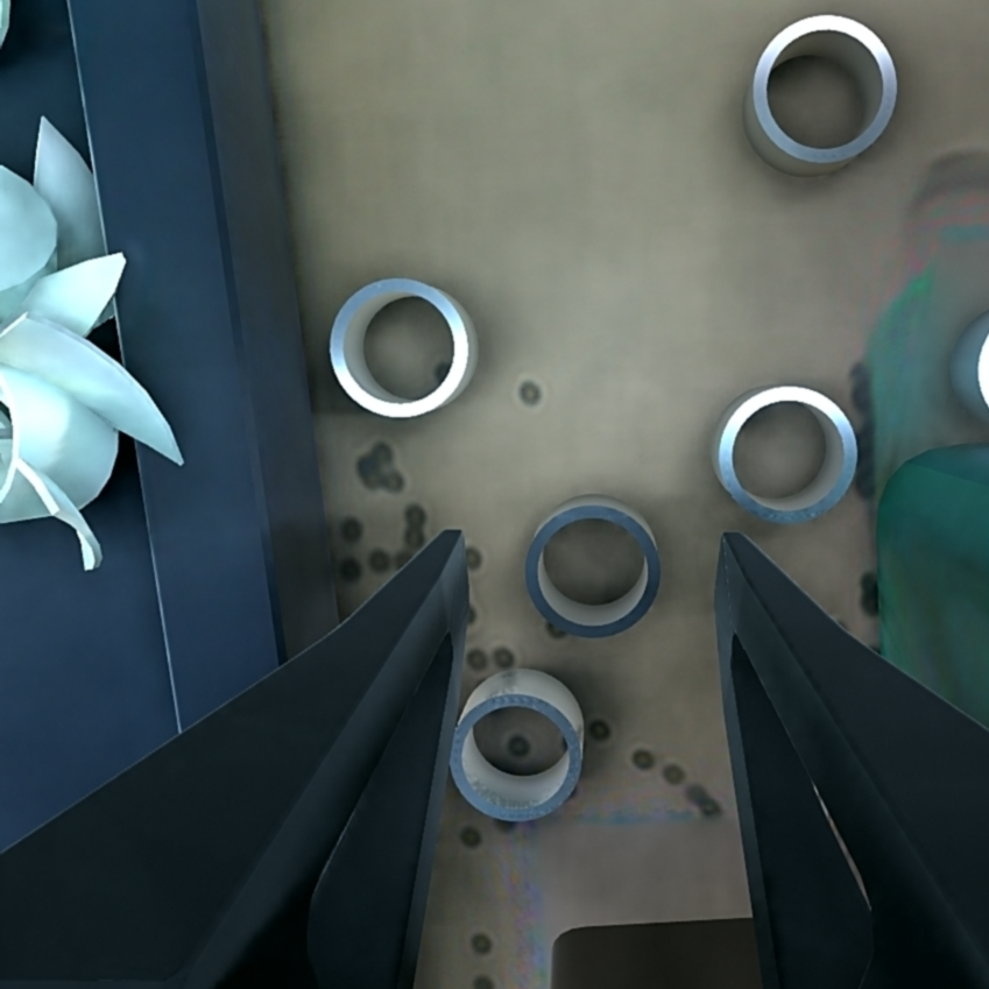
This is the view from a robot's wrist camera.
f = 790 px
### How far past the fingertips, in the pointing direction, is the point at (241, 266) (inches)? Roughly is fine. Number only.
1

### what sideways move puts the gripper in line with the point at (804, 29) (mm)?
right by 35

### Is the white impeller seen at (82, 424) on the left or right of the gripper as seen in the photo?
left

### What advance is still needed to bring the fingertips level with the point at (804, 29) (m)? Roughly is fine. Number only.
0.05

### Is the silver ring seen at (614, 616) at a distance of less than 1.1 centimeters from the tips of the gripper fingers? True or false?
false

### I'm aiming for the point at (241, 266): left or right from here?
left

